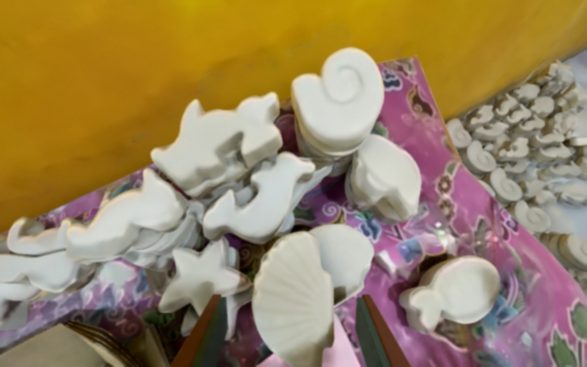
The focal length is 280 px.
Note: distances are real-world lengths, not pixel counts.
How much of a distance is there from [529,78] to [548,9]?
28.2cm

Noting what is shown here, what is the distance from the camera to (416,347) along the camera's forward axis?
8.24 inches

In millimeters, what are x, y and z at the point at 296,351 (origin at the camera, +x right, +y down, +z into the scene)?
(2, 85, 140)

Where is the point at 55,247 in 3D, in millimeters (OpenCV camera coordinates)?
(-170, 46, 198)

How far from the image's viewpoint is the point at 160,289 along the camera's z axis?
22.8 centimetres

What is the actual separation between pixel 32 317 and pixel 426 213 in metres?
0.339

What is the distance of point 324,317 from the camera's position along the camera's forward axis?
0.478 ft

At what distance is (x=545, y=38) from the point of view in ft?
2.115

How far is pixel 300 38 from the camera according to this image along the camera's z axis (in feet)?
1.014

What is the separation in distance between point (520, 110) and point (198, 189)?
2.702ft

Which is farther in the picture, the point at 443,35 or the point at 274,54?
the point at 443,35

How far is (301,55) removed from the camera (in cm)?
33.1

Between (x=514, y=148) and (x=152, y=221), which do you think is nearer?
(x=152, y=221)

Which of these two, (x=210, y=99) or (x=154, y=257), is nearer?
(x=154, y=257)

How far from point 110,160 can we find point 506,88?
92.6cm

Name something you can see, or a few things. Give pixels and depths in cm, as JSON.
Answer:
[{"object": "plaster shark", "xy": [255, 115], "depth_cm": 19.7}, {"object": "white spiral seashell", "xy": [336, 128], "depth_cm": 19.2}, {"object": "plaster dolphin", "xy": [251, 216], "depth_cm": 18.9}, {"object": "plaster scallop", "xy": [299, 276], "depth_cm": 15.4}]

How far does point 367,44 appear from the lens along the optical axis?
1.237 feet

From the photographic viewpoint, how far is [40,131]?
0.245m
